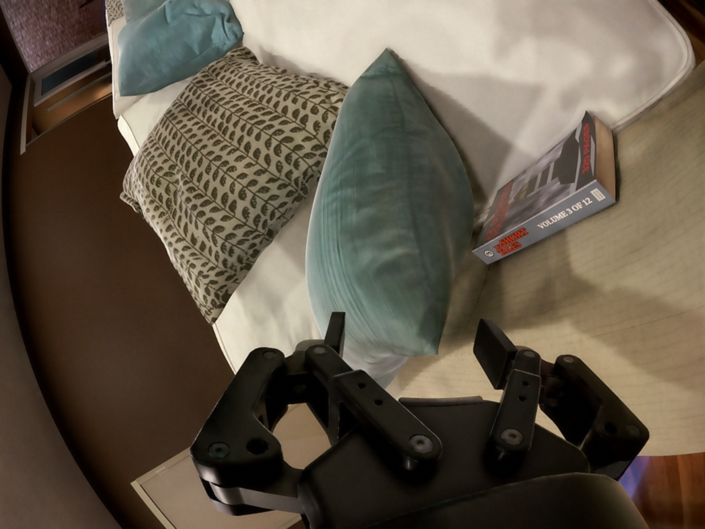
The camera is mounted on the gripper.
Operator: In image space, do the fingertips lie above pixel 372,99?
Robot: no
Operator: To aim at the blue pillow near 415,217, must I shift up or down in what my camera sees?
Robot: up
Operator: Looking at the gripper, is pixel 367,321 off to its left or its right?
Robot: left
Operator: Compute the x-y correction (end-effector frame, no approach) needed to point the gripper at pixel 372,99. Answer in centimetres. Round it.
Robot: 2 to the left, 17 up
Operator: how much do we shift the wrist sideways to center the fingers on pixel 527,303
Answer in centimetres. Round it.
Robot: 11 to the right
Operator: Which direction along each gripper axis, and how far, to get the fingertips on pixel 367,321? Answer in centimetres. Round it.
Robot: 2 to the left, 2 down, 4 forward
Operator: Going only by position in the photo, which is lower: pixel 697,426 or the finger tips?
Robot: pixel 697,426
